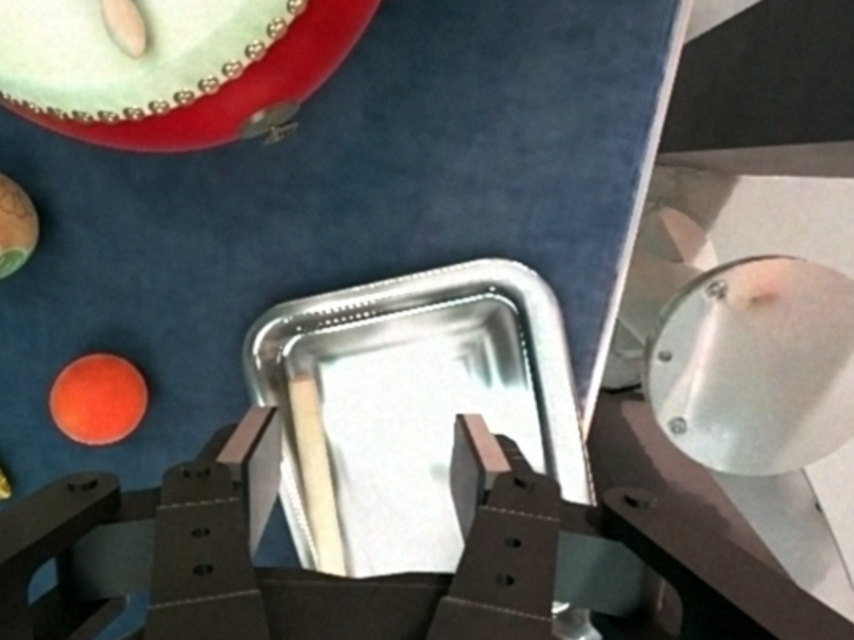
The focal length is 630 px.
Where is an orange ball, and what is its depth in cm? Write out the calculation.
Pixel: (104, 384)
Opposite edges: (98, 355), (98, 443)
Span in pixels = 443 − 355 = 88 px
Actual span ≈ 5.3 cm
Distance = focal length × actual span / span in pixels = 630 × 5.3 / 88 = 37.9 cm
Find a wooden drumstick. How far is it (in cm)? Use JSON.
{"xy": [313, 440], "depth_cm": 38.1}
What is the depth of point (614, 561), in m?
0.107
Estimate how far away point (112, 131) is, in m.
0.269
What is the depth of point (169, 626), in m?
0.064
